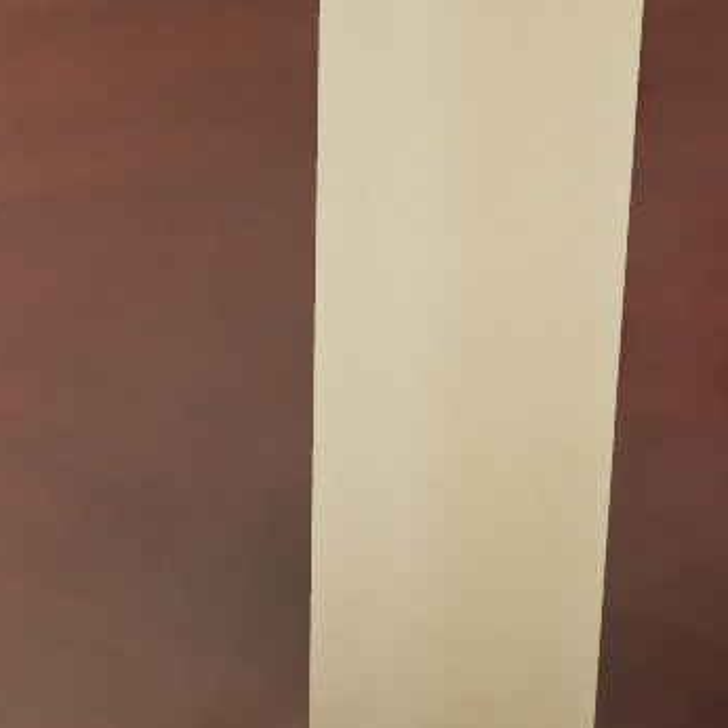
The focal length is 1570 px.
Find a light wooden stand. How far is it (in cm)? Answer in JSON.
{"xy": [531, 207], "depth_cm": 9.6}
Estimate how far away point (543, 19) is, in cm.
9.3
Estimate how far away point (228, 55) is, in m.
0.347
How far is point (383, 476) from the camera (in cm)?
10.1
